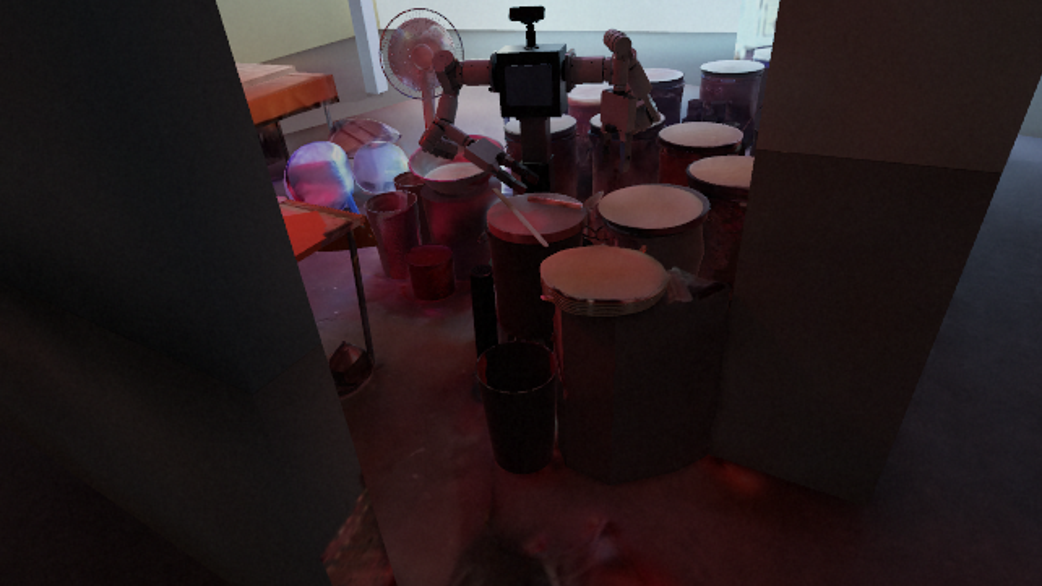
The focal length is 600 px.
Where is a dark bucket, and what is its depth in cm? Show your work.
Pixel: (510, 385)
Opposite edges: (516, 340), (516, 473)
Size in pixels = 473 − 340 = 133 px
Real size ≈ 50.4 cm
Depth = focal length × real size ÷ size in pixels = 600 × 50.4 ÷ 133 = 227.4 cm
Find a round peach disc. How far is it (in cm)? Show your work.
Pixel: (596, 271)
Opposite edges: (544, 272), (663, 272)
Size in pixels = 663 − 544 = 119 px
Real size ≈ 37.5 cm
Depth = focal length × real size ÷ size in pixels = 600 × 37.5 ÷ 119 = 189.1 cm
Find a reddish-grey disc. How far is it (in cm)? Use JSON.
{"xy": [565, 219], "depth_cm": 225.4}
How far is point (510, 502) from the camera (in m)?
2.178
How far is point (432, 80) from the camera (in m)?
3.486
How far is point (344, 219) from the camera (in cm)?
244.4
